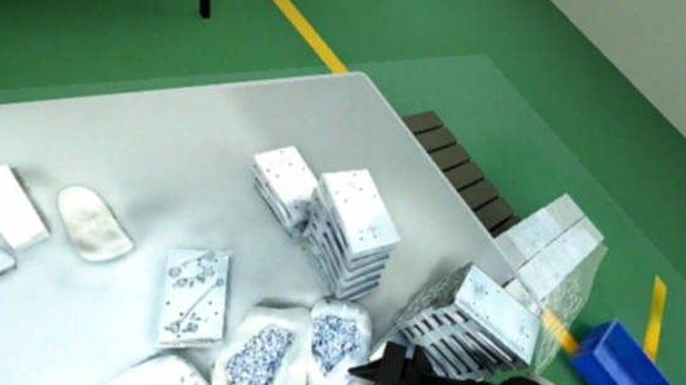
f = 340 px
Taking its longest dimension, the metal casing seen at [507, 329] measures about 137 mm.
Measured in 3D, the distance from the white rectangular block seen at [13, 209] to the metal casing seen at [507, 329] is 687 mm.
